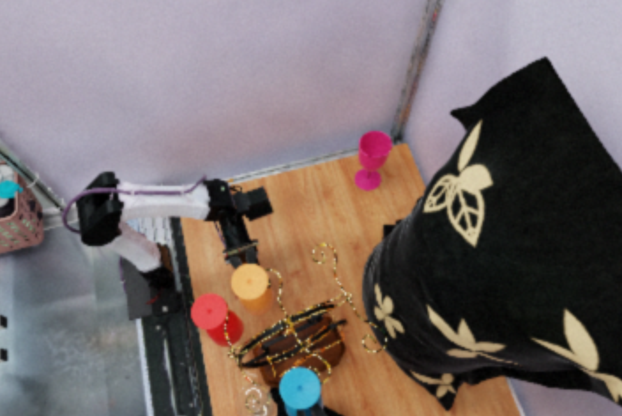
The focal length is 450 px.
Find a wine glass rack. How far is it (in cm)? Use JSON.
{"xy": [318, 333], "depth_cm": 108.2}
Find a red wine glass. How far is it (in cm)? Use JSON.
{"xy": [207, 314], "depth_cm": 91.8}
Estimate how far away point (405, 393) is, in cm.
107.3
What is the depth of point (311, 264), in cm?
121.7
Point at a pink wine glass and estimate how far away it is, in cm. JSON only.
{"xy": [370, 160], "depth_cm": 115.0}
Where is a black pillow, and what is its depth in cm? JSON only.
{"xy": [539, 204], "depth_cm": 57.3}
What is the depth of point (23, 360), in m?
1.177
